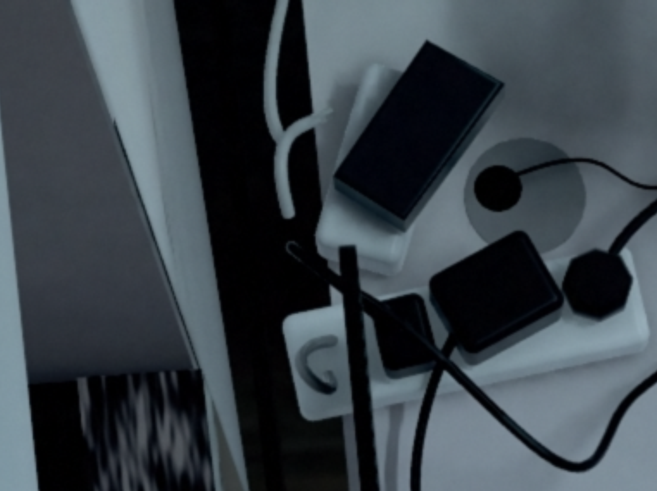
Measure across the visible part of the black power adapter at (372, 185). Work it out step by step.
True span: about 13.4 cm
Opposite edges: (329, 258), (453, 53)
Apparent span = sqrt((453 - 329)^2 + (258 - 53)^2) = 240 px
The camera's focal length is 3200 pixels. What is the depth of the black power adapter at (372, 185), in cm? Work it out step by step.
Depth = focal length * true span / apparent span = 3200 * 13.4 / 240 = 178.7 cm
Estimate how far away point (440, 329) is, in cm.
178.2
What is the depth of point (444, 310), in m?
1.75
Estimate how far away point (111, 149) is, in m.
1.22
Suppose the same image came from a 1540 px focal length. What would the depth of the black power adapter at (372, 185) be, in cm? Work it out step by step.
Depth = focal length * true span / apparent span = 1540 * 13.4 / 240 = 86.0 cm
